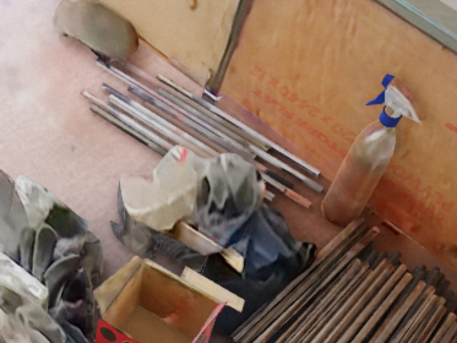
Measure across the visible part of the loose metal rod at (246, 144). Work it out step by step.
Physical size ≈ 34.8 cm
Edges: (157, 90), (322, 191)
Size in the image = √((322 − 157)² + (191 − 90)²) = 193 px
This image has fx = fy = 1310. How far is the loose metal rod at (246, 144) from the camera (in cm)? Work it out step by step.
Distance from the camera = focal length × physical size ÷ size in the image = 1310 × 34.8 ÷ 193 = 236.2 cm
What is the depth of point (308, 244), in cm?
214.6
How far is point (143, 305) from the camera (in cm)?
206.9
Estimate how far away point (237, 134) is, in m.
2.325
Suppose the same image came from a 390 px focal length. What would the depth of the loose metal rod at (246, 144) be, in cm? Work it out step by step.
Distance from the camera = focal length × physical size ÷ size in the image = 390 × 34.8 ÷ 193 = 70.3 cm
